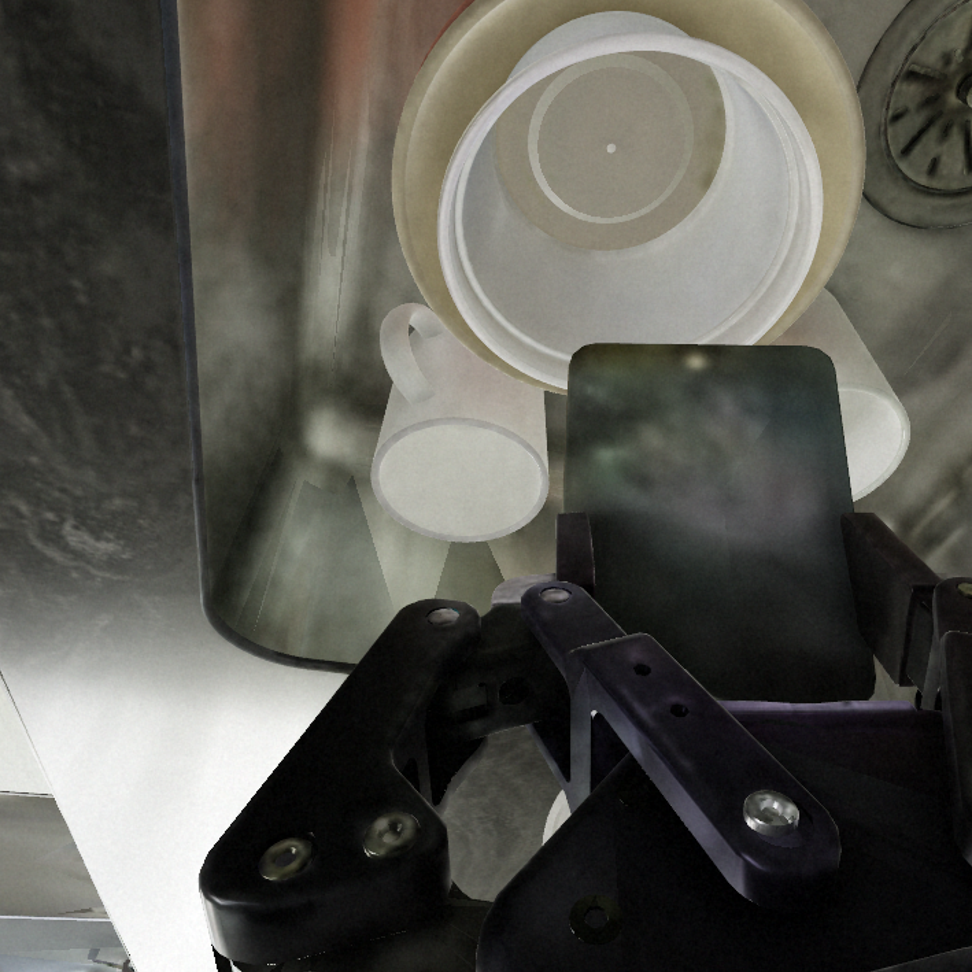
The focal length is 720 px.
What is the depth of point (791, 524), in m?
0.164
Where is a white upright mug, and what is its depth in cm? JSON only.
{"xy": [431, 444], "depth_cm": 37.7}
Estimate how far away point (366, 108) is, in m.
0.286
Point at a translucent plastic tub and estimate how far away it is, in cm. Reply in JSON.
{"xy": [655, 231], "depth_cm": 29.9}
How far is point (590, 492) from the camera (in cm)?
16.9
